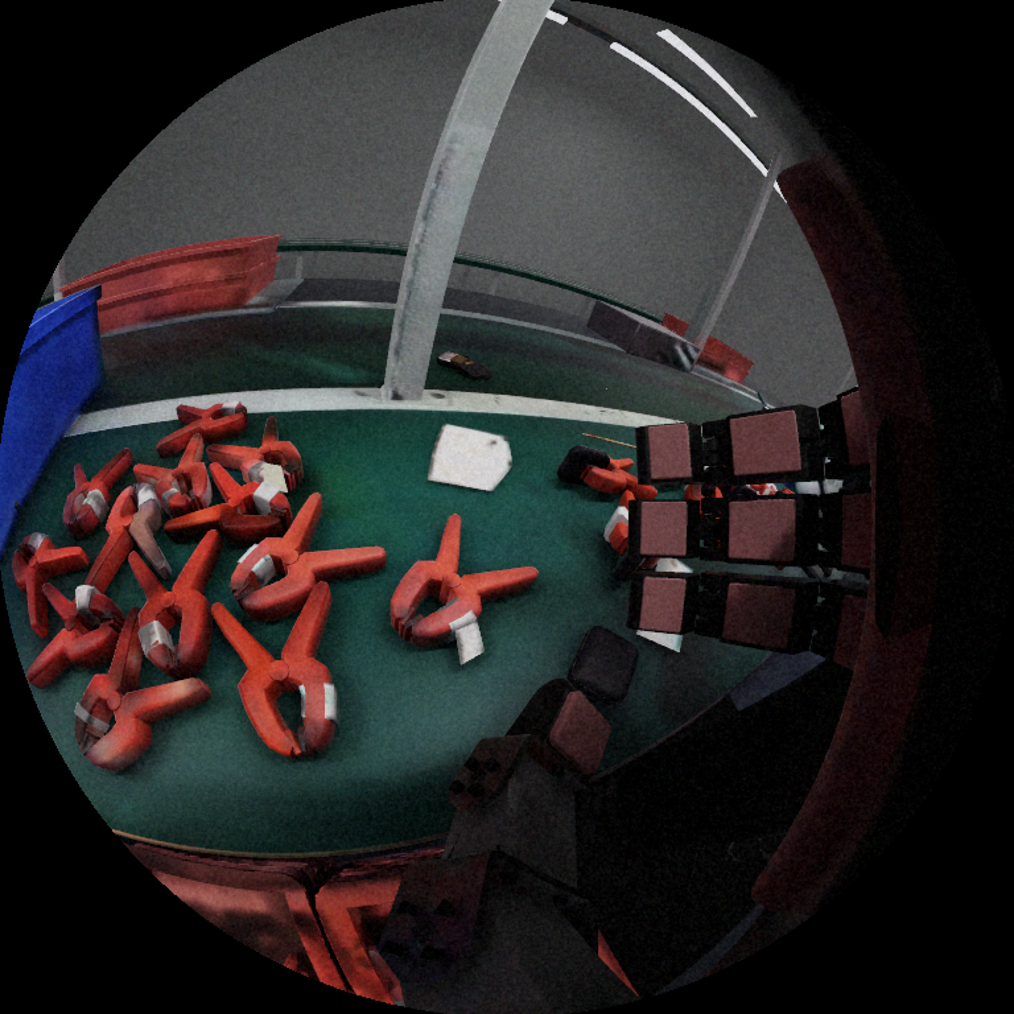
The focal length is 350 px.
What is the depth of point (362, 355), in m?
0.37
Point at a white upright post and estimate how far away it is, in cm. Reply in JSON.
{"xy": [421, 292], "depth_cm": 24.5}
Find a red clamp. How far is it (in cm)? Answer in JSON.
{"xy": [202, 421], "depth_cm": 19.6}
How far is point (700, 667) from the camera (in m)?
0.19
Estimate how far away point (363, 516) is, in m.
0.20
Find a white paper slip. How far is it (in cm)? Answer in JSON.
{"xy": [481, 460], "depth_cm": 27.6}
